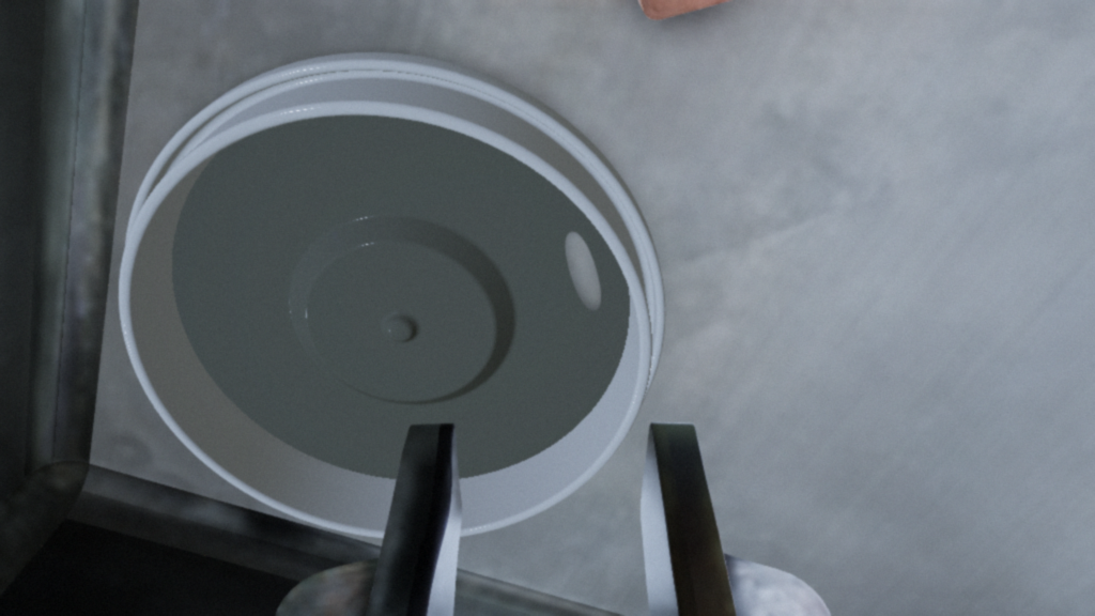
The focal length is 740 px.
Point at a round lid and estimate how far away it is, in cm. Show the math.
Location: (368, 189)
Edges: (127, 229), (658, 362)
Apparent size = √((658 - 127)² + (362 - 229)²) = 547 px
Actual size ≈ 9.9 cm
Depth = focal length × actual size / apparent size = 740 × 9.9 / 547 = 13.4 cm
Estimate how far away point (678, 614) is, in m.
0.09
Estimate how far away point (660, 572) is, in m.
0.10
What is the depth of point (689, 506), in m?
0.10
